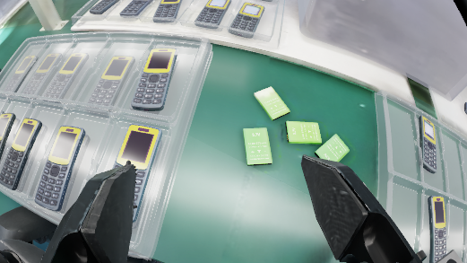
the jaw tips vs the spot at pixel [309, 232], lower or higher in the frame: higher
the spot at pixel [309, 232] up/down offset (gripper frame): 6.2 inches down
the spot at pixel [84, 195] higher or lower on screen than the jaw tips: lower
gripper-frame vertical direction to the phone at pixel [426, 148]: down
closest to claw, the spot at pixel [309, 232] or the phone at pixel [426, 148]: the spot at pixel [309, 232]
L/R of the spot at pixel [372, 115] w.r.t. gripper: right
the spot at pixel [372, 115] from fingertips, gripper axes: 11.7 inches right, then 2.0 inches down, then 8.0 inches forward
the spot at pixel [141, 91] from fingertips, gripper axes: 3.5 inches left, then 0.8 inches down, then 8.6 inches forward
